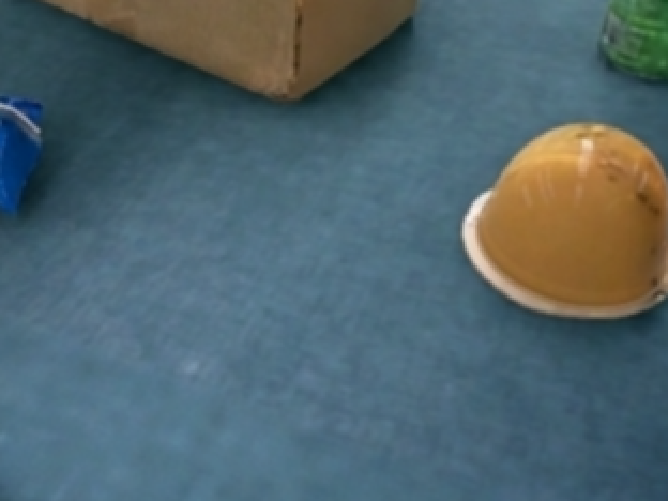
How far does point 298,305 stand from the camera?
345 mm

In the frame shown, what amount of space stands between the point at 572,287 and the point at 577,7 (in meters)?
0.27

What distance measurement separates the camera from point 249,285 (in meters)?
0.35

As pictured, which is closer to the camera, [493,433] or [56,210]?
[493,433]

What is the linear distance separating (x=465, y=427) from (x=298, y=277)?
89 mm

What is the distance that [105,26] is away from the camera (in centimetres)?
48.7

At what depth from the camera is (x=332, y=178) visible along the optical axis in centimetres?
40.5

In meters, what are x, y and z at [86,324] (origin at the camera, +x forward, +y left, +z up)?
(0.327, 0.095, -0.029)

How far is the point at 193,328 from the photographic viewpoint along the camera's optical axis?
33.1 centimetres

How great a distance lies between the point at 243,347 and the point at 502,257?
0.11 meters

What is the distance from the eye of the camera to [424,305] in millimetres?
351

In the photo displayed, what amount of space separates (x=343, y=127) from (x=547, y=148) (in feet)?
0.39

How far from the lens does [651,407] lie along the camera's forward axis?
32.5cm

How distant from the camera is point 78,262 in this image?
1.151 ft

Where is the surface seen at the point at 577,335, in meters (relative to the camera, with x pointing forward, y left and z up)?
(0.347, -0.090, -0.031)

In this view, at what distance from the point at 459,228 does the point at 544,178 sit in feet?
0.18

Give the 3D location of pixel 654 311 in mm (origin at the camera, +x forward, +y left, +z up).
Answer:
(360, -123, -23)

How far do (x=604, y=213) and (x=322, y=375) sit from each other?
12.0 centimetres

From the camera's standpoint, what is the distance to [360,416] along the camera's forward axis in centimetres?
30.9
